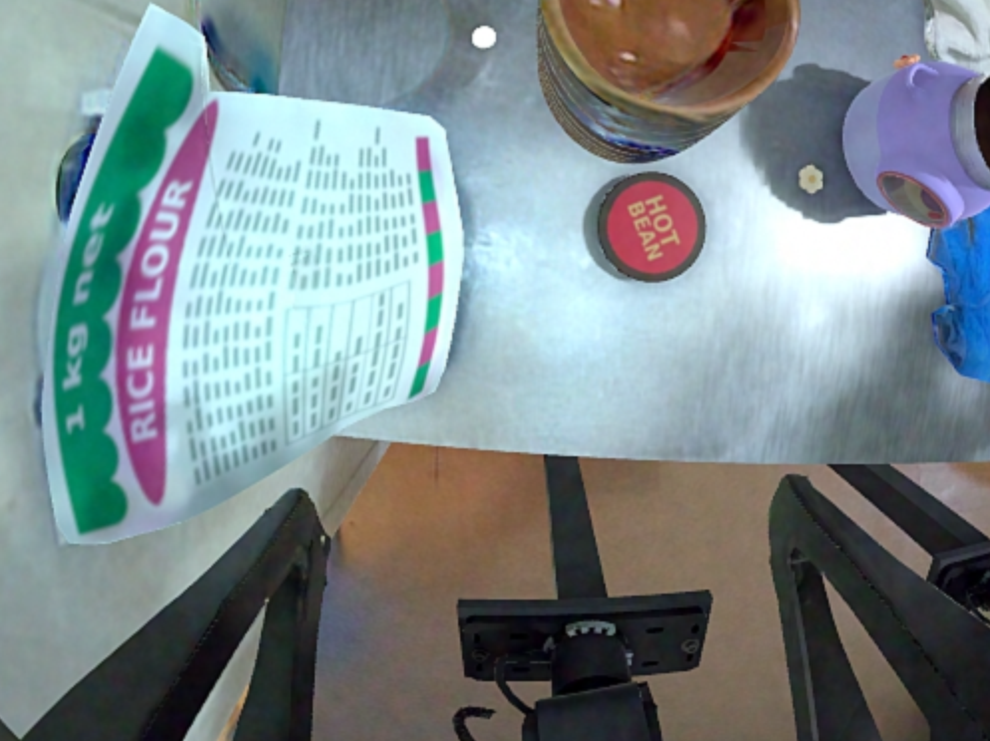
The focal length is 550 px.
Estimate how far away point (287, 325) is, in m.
0.213
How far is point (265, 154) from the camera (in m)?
0.196
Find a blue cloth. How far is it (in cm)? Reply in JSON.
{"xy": [973, 273], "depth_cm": 35.3}
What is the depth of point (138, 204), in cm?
14.1
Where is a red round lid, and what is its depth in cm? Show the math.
Location: (638, 216)
Edges: (611, 188), (690, 266)
Span in pixels = sqrt((690 - 611)**2 + (266 - 188)**2) = 111 px
Physical span ~ 7.1 cm
Depth = focal length * physical span / span in pixels = 550 * 7.1 / 111 = 35.2 cm
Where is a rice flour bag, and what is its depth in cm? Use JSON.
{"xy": [275, 327], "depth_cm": 20.8}
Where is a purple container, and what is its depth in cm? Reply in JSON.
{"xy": [915, 158], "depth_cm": 25.5}
